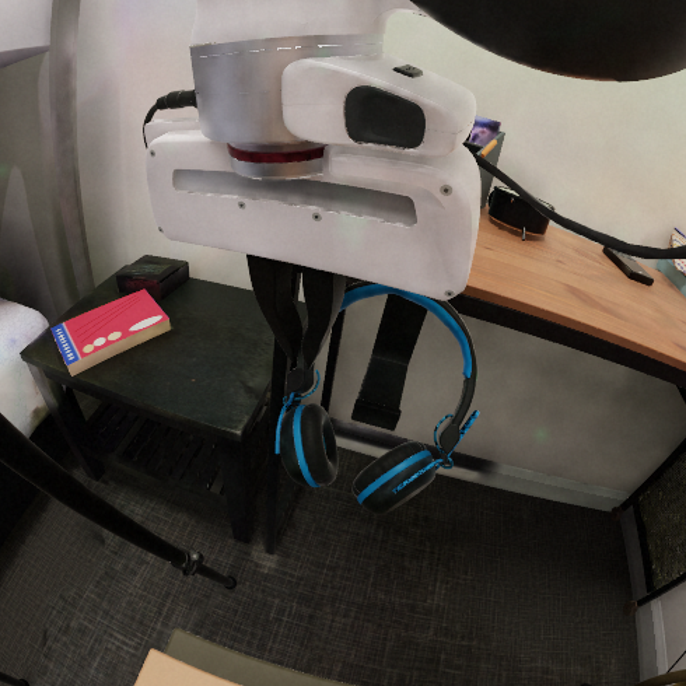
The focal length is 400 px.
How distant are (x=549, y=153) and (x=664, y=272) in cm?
31.3

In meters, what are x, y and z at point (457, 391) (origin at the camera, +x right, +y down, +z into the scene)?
(0.270, 0.113, 0.903)

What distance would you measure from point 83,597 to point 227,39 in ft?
3.324

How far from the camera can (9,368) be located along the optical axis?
0.591 metres

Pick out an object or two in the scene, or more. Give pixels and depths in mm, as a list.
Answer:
- black headphone hanger [394,328]: 376 mm

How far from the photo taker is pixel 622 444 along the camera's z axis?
85.2cm

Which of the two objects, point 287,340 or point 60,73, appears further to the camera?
point 60,73

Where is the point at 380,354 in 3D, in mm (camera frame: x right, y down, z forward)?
(37, 12, 398)

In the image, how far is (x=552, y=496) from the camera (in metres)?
1.006

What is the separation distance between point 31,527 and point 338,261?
1082 millimetres

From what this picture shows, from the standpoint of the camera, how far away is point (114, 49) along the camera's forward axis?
24.02 inches

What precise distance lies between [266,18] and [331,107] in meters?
0.043

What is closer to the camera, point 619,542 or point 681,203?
point 681,203

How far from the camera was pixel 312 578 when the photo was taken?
0.781 m

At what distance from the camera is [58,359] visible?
1.941 feet

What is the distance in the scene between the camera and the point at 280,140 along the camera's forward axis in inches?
5.65

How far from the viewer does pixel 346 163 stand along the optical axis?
15.1 cm

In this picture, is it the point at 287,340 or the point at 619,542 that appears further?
the point at 619,542
